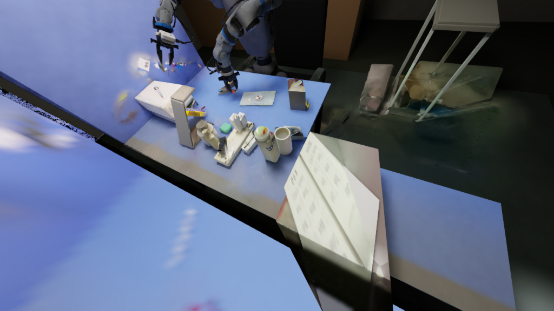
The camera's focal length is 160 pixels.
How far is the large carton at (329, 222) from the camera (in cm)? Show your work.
Physical span ≈ 24.7 cm
Edge pixels: (279, 227), (384, 218)
Span in pixels = √((384 - 279)² + (227 - 218)²) = 105 px
Depth = focal length · physical span / span in pixels = 160 · 24.7 / 105 = 37.6 cm
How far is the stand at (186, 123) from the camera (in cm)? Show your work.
Physical span ≈ 25.2 cm
Edge pixels: (181, 85), (189, 146)
Span in pixels = √((189 - 181)² + (146 - 85)²) = 62 px
Depth = focal length · physical span / span in pixels = 160 · 25.2 / 62 = 65.0 cm
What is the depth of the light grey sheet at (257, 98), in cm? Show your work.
Physical span ≈ 17.9 cm
Edge pixels: (240, 99), (274, 98)
Span in pixels = √((274 - 240)² + (99 - 98)²) = 34 px
Depth = focal length · physical span / span in pixels = 160 · 17.9 / 34 = 84.2 cm
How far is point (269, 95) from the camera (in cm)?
81.0
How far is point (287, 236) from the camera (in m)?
0.386
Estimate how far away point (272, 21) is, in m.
0.776
